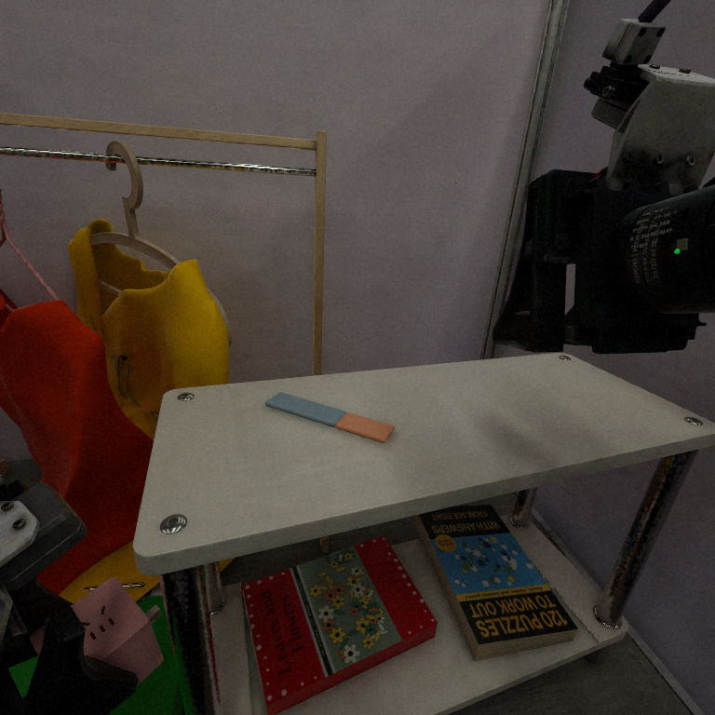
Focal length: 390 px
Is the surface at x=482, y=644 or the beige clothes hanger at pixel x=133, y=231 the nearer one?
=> the surface at x=482, y=644
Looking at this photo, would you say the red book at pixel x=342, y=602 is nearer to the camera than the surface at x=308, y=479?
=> nope
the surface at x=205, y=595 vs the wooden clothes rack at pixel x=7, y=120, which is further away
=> the wooden clothes rack at pixel x=7, y=120
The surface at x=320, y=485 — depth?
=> 27.0 cm
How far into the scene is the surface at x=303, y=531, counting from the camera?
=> 24.1 cm
